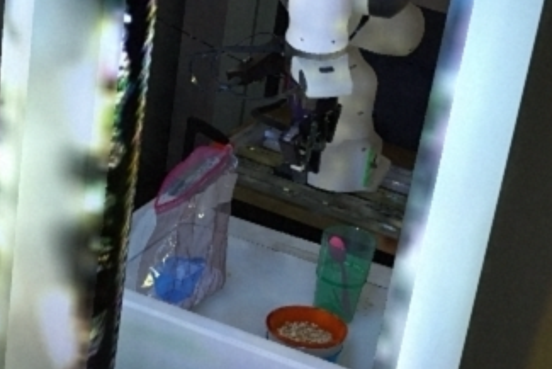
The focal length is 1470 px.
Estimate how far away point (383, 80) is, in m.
3.153
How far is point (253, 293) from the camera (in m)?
2.338
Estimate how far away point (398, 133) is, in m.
3.187
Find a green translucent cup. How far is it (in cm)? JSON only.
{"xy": [345, 283], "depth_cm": 223.1}
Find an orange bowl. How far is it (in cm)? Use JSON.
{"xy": [326, 323], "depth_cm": 217.0}
